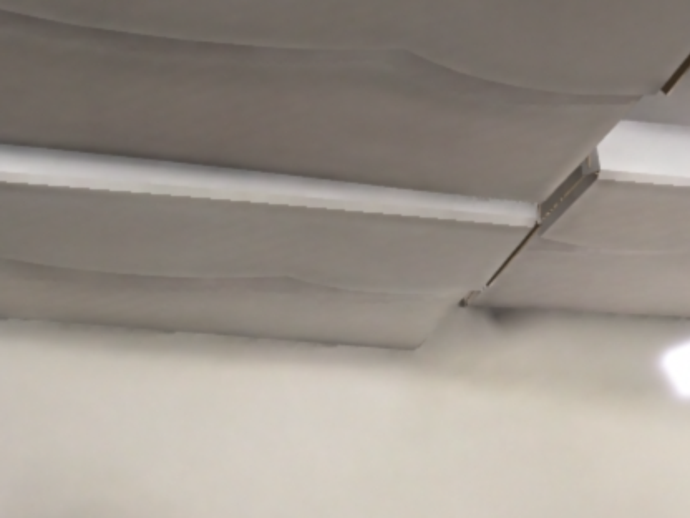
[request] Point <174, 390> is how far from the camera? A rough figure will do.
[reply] Close to 27 centimeters.
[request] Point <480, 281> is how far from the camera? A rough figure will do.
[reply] Its depth is about 25 centimeters.
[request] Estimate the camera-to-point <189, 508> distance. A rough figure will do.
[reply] Around 26 centimeters.
